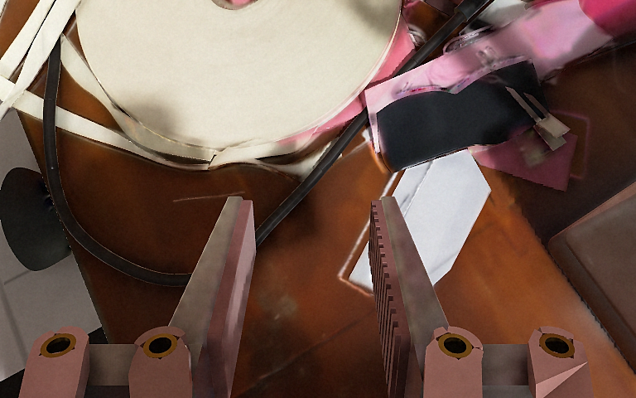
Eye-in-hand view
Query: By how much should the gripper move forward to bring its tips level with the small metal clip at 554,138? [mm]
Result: 101 mm
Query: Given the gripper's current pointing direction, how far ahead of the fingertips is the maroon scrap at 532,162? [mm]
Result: 95 mm
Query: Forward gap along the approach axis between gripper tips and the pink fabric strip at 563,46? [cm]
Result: 13.3 cm
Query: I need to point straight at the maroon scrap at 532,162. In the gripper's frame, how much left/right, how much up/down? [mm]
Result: Right: 106 mm / down: 23 mm
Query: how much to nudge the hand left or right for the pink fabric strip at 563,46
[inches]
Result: Right: 4.9 in
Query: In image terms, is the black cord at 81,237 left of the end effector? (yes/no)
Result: Yes
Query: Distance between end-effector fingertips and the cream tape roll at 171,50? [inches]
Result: 6.1 in
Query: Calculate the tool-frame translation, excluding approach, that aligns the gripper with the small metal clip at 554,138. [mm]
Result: Right: 116 mm / down: 13 mm
